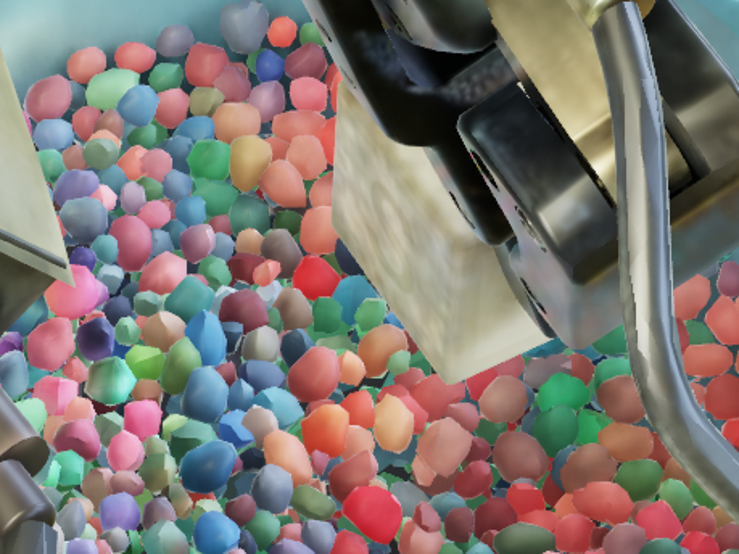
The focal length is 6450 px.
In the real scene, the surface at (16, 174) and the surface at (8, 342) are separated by 26.3 cm, point to point.
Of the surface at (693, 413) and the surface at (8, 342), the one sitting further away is the surface at (8, 342).
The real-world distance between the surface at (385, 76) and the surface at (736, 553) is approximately 15.5 cm.
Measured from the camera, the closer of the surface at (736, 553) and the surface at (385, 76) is the surface at (385, 76).
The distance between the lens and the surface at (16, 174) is 62.6 cm.
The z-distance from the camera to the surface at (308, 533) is 87.3 cm.
